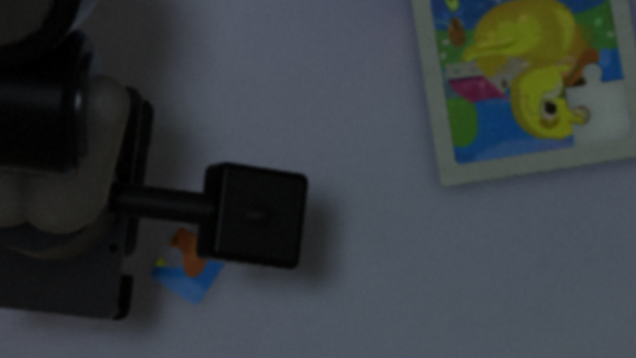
pixel column 272, row 156 z-depth (meters): 1.10
pixel column 272, row 156 / the duck puzzle board at pixel column 617, row 132 distance (meters): 0.17
3D distance between pixel column 479, row 322 and pixel column 360, row 345 (meters): 0.06
the duck puzzle board at pixel column 617, row 132 depth value (meters): 1.08
viewer distance to pixel column 215, row 7 (meters): 1.11
pixel column 360, row 345 depth (meters): 1.08
lens-to-pixel column 498, row 203 distance (meters): 1.09
